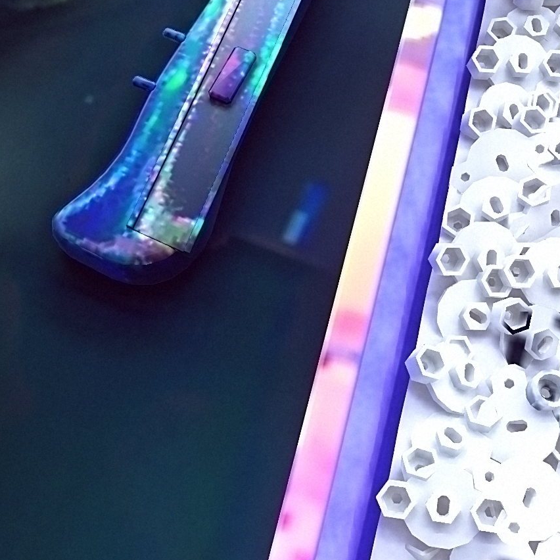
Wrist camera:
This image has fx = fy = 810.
Operator: Distance of the blue utility knife located at 167,188 from camera < 40 centimeters? (yes/no)
Robot: Yes.
Operator: From the camera's point of view, is point 11,217 or point 410,380 farther away?
Robot: Point 11,217.
Operator: If you measured straight from the blue utility knife located at 167,188 to point 410,380 with a ruler, what would you get? Answer in centimeters.
Robot: Approximately 8.1 centimeters.
Operator: how far away is point 244,75 from the camera in this shot
Answer in centimeters.
Robot: Approximately 22.7 centimeters.
